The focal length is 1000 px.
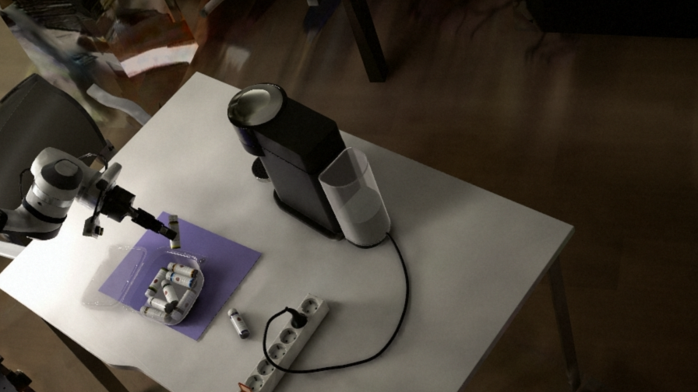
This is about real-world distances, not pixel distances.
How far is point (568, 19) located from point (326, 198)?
1.608m

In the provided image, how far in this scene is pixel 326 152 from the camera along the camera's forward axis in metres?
2.143

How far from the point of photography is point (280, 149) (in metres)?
2.162

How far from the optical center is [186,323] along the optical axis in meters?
2.280

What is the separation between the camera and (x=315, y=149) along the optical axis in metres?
2.113

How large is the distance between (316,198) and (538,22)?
1.596m

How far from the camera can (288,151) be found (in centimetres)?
213.6

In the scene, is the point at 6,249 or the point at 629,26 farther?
the point at 629,26

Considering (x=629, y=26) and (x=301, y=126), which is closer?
(x=301, y=126)

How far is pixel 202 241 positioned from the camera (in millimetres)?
2421

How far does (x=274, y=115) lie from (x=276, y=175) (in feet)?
0.558

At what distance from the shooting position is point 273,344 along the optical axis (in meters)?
2.136

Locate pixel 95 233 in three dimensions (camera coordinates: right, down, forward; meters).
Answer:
(-0.574, 0.085, 2.260)

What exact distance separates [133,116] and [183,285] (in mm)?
757

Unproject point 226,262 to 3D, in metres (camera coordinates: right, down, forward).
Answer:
(-0.289, 0.157, 2.361)

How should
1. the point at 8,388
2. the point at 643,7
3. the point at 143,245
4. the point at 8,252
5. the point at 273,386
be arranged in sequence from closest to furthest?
the point at 273,386 → the point at 8,388 → the point at 143,245 → the point at 8,252 → the point at 643,7

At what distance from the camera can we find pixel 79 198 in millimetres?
2264
